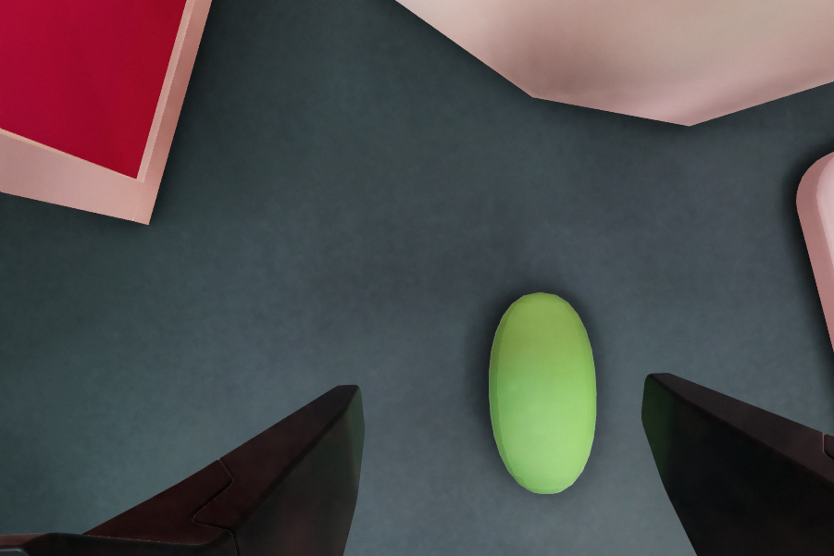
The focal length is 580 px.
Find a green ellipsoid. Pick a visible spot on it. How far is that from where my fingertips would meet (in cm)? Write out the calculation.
Where the fingertips would meet: pixel (503, 406), depth ≈ 11.0 cm
Green ellipsoid: pixel (545, 438), depth ≈ 16.9 cm
Forward = object depth − fingertip depth = 16.9 − 11.0 = 5.9 cm
Right of the fingertips ≈ 1.5 cm
Down from the fingertips ≈ 1.6 cm
Total distance = √(forward² + right² + down²) = √(5.9² + 1.5² + 1.6²) = 6.3 cm
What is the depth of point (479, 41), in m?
0.176
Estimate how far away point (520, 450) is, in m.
0.172
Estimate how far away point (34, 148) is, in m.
0.132
